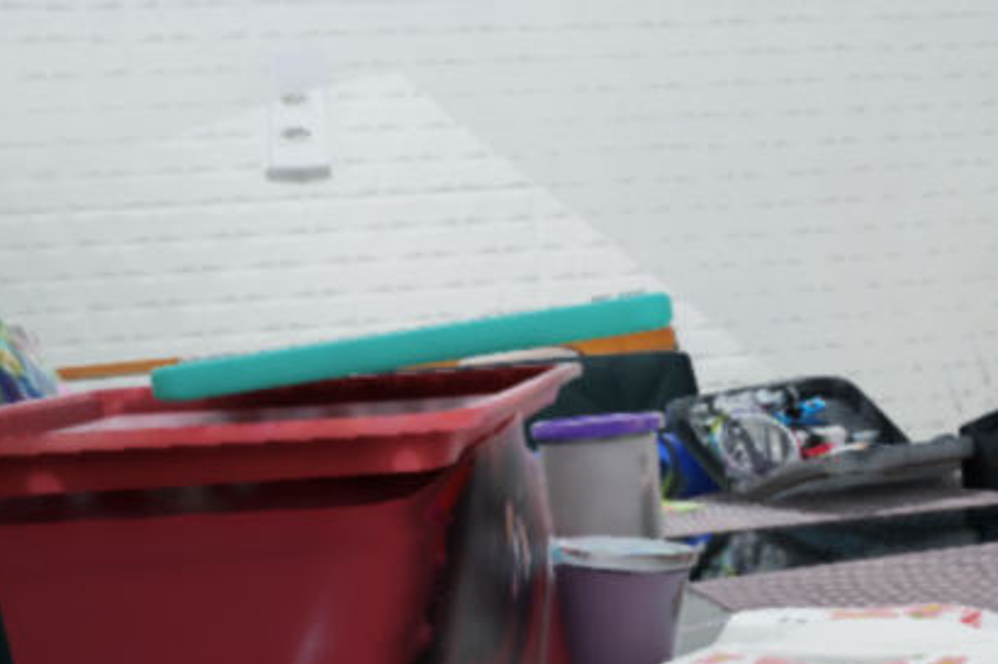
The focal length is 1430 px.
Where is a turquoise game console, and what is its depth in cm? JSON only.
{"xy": [475, 336], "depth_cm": 57.9}
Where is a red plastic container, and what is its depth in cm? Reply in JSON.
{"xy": [27, 463], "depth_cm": 42.2}
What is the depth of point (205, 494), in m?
0.460
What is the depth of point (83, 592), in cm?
41.7
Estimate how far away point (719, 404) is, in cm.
121.4
